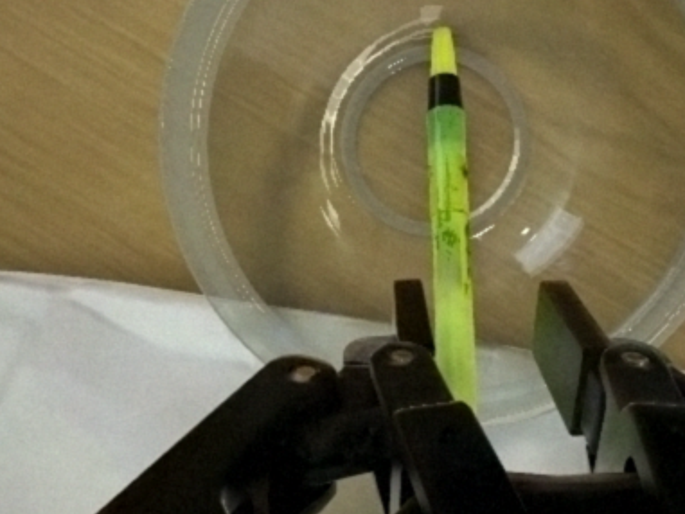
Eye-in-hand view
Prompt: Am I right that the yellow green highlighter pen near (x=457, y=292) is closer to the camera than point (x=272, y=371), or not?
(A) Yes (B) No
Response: B

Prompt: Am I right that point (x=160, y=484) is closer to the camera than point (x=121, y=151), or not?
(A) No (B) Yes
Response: B

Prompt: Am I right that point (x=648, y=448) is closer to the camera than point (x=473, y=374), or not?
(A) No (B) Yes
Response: B

